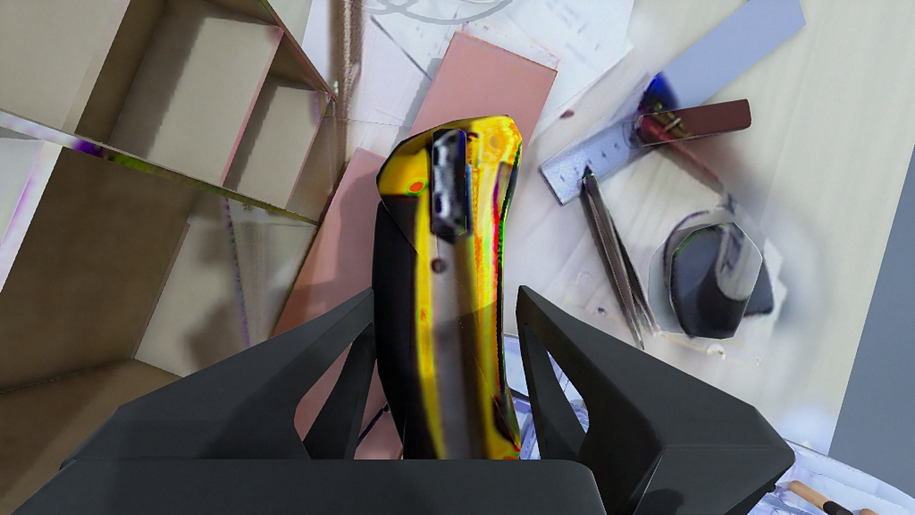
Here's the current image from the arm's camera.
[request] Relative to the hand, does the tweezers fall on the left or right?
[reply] right
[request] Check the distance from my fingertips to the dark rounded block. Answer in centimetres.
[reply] 15.9
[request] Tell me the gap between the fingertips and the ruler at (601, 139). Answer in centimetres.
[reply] 15.3
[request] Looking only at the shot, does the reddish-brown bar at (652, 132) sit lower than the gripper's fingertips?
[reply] no
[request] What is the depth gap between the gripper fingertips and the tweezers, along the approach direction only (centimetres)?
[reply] 5.9
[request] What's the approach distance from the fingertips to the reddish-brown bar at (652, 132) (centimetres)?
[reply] 10.2
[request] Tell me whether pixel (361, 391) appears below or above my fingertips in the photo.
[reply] below
